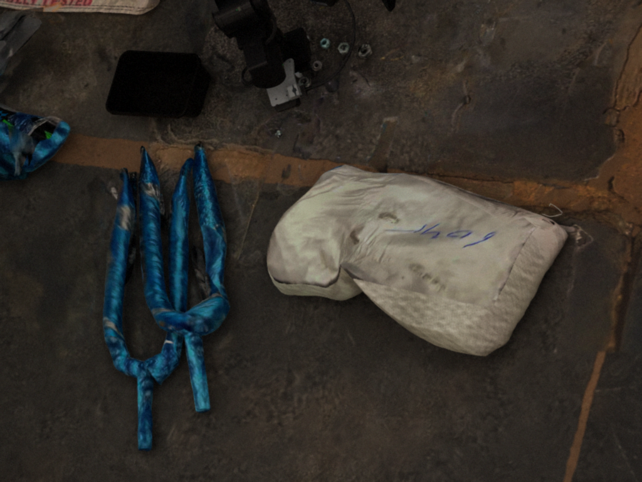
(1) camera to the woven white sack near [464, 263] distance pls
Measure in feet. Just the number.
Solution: 13.5
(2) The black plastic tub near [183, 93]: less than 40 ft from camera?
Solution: Yes.
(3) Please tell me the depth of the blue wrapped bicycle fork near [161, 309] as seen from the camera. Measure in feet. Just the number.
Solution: 14.4
